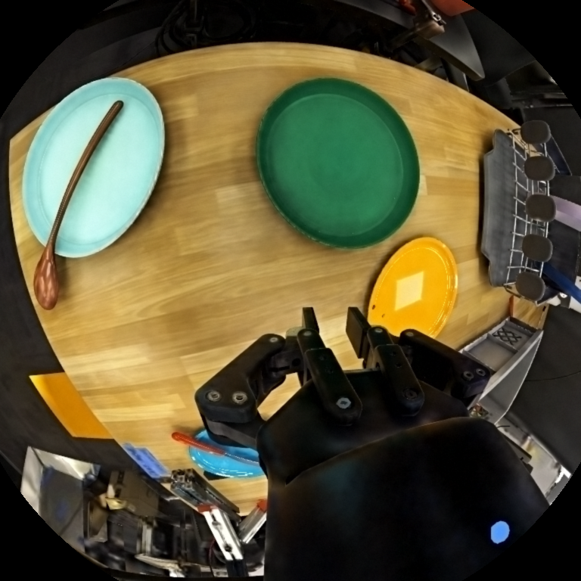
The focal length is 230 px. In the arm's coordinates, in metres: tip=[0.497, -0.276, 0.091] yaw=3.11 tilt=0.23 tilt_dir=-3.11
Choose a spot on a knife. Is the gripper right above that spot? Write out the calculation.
Knife: pixel (213, 451)
Spot straight below the gripper: (299, 287)
Error right in the picture ≈ -0.129 m
Error up in the picture ≈ -0.235 m
Picture right, in the arm's axes = (cos(yaw), sin(yaw)) = (cos(3.11), sin(3.11)) = (-1.000, 0.032)
Picture up, in the arm's axes = (-sin(yaw), cos(yaw)) = (-0.032, -1.000)
Move = error right * picture right + error up * picture up = -0.129 * (-1.000, 0.032) + (-0.235) * (-0.032, -1.000) = (0.137, 0.231) m
Target = tip + move = (0.497, -0.276) + (0.137, 0.231) = (0.634, -0.045) m
Length of the move = sqrt(0.137^2 + 0.231^2) = 0.269 m
Lined up (within 0.02 m)? 0.269 >= 0.02, so no
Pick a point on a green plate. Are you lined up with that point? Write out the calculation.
Green plate: pixel (371, 169)
Spot straight below the gripper: (299, 287)
Error right in the picture ≈ 0.082 m
Error up in the picture ≈ 0.132 m
Picture right, in the arm's axes = (cos(yaw), sin(yaw)) = (cos(3.11), sin(3.11)) = (-1.000, 0.032)
Picture up, in the arm's axes = (-sin(yaw), cos(yaw)) = (-0.032, -1.000)
Move = error right * picture right + error up * picture up = 0.082 * (-1.000, 0.032) + 0.132 * (-0.032, -1.000) = (-0.086, -0.129) m
Target = tip + move = (0.497, -0.276) + (-0.086, -0.129) = (0.411, -0.405) m
Length of the move = sqrt((-0.086)^2 + (-0.129)^2) = 0.155 m
Lined up (within 0.02 m)? 0.155 >= 0.02, so no
